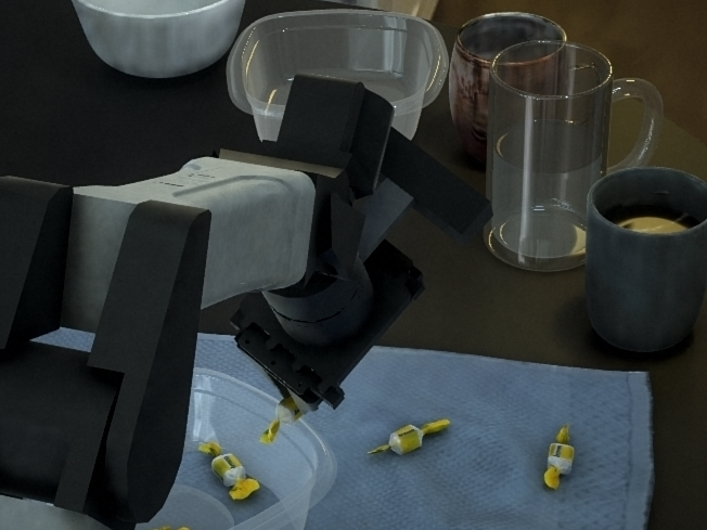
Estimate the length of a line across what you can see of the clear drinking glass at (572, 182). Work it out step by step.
Real size ~ 16.5 cm
Edges: (569, 268), (578, 43)
Apparent size = sqrt((578 - 569)**2 + (268 - 43)**2) = 225 px
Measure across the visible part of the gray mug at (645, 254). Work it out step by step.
Real size ~ 13.0 cm
Edges: (645, 166), (645, 352)
Apparent size = 352 - 166 = 186 px
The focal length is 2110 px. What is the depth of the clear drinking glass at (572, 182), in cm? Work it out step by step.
Depth = focal length * real size / apparent size = 2110 * 16.5 / 225 = 154.7 cm
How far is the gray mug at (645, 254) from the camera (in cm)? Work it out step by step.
Depth = focal length * real size / apparent size = 2110 * 13.0 / 186 = 147.5 cm
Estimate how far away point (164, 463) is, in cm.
84.0
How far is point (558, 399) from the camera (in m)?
1.428
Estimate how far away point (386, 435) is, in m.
1.395
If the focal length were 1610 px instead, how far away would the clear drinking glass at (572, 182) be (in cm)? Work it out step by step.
Depth = focal length * real size / apparent size = 1610 * 16.5 / 225 = 118.1 cm
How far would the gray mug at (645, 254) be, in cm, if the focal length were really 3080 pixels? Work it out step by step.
Depth = focal length * real size / apparent size = 3080 * 13.0 / 186 = 215.3 cm
